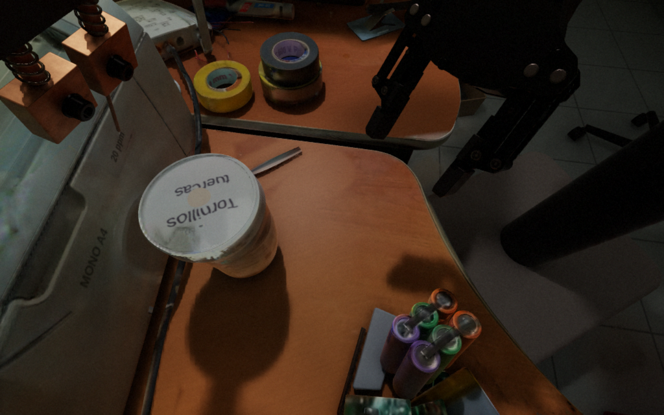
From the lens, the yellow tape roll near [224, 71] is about 34 centimetres away.
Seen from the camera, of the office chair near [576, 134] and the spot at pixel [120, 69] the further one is the office chair near [576, 134].
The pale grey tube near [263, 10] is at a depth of 40 centimetres.
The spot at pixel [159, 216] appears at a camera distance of 18 centimetres.
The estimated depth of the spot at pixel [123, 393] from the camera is 21 centimetres.
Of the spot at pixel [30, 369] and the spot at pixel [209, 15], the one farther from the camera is the spot at pixel [209, 15].
